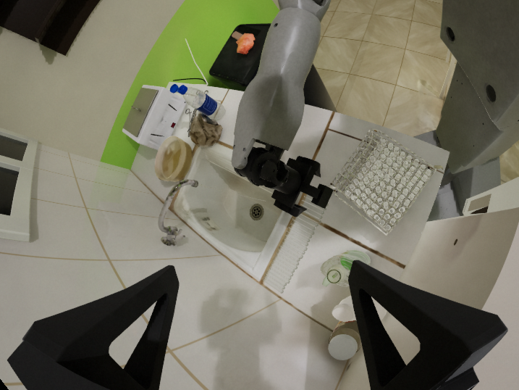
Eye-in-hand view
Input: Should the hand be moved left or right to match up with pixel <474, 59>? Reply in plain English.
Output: To center on pixel <474, 59>, the arm must translate right.
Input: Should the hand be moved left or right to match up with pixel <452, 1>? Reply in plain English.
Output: To center on pixel <452, 1>, the arm must translate right.
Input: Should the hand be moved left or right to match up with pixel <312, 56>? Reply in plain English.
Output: To center on pixel <312, 56>, the arm must translate right.
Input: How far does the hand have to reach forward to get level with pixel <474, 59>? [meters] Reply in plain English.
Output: Only counting the approach direction, pixel <474, 59> is forward of the fingertip plane by 0.159 m.
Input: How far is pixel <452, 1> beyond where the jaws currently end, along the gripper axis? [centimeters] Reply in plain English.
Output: Counting only the direction the gripper points, pixel <452, 1> is ahead of the jaw tips by 16.0 cm.
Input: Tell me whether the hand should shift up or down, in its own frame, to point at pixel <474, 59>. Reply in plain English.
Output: To aim directly at pixel <474, 59>, the end effector must shift, in its own frame, up.
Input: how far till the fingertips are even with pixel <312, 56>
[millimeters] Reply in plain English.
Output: Pixel <312, 56> lies ahead of the gripper tips, along the gripper axis, by 355 mm.
